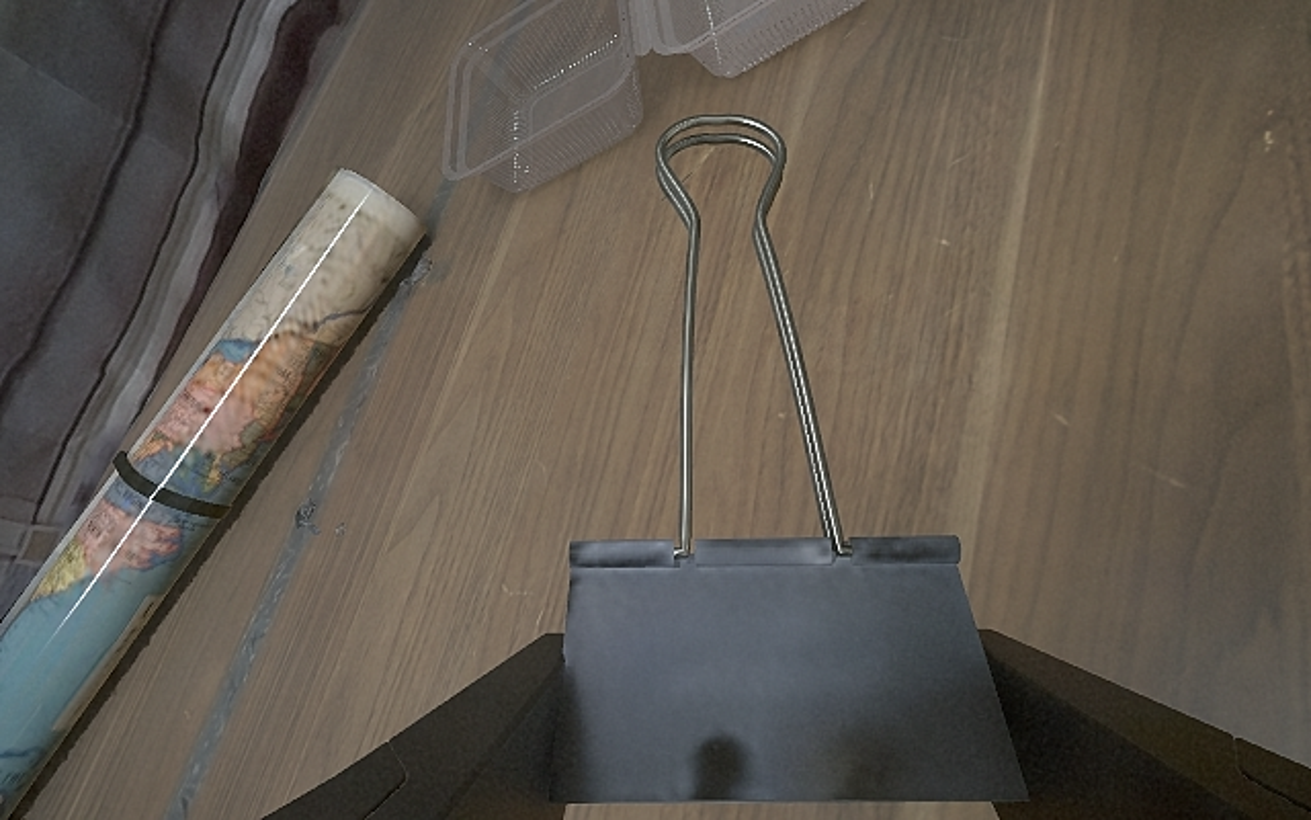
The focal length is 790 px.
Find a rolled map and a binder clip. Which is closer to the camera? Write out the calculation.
Rolled map: pixel (148, 544), depth ≈ 45.0 cm
Binder clip: pixel (654, 673), depth ≈ 9.3 cm
Compare the depths: 9.3 < 45.0
Answer: binder clip
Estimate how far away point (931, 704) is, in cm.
8.9
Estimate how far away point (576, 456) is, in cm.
36.3
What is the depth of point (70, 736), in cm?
47.8
